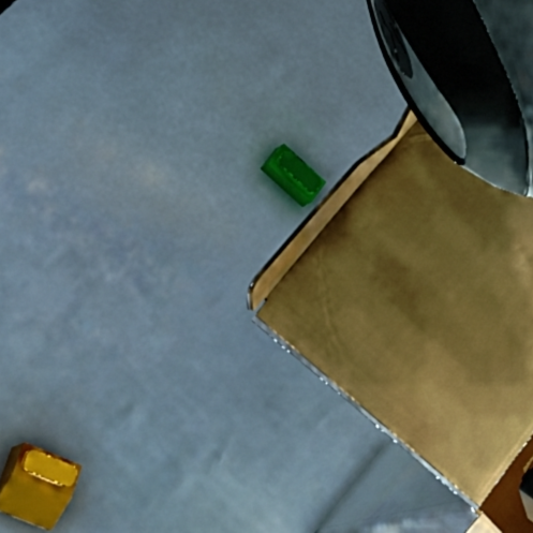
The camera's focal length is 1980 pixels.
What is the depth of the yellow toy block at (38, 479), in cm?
97.6
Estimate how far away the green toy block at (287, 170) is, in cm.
105.4
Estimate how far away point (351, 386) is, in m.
0.88
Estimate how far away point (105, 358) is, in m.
1.00
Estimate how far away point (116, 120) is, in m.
1.03
